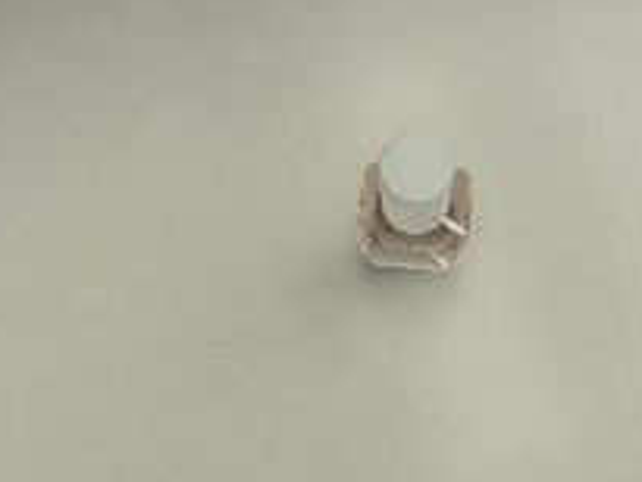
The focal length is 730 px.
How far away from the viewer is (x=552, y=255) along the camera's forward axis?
195mm

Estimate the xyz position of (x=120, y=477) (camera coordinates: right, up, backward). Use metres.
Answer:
(-0.058, -0.069, -0.198)

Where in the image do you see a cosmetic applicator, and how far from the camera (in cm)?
[427,186], 13.2 cm

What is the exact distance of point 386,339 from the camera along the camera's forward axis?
0.645 ft

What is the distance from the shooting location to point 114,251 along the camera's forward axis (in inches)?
8.28

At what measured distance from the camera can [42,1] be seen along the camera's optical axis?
0.230m

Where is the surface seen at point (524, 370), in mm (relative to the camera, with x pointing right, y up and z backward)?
(55, -36, -190)

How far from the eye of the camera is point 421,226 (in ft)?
0.500

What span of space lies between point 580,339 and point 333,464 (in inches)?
2.99

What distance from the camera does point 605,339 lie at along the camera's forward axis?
0.620ft

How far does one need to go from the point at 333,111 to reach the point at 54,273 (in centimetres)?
9.8

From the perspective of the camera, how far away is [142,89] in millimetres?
219

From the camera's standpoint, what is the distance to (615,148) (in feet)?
0.650

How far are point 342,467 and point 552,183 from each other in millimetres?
99

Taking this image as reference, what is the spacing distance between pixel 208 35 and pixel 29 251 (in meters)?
0.088
